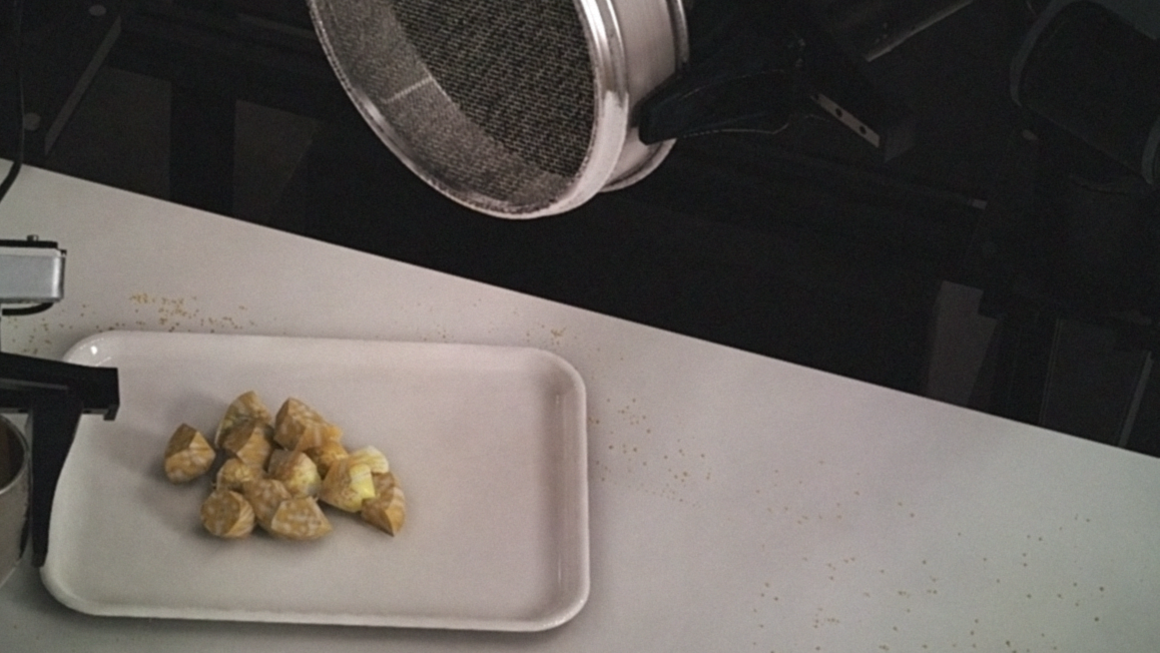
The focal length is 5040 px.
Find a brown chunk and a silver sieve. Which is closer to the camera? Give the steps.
Brown chunk: at (297, 433), depth ≈ 243.8 cm
Silver sieve: at (622, 0), depth ≈ 215.3 cm
Compare the depths: 215.3 < 243.8
Closer: silver sieve
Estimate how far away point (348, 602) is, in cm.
239.5
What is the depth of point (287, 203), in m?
3.354
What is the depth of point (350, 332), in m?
2.537
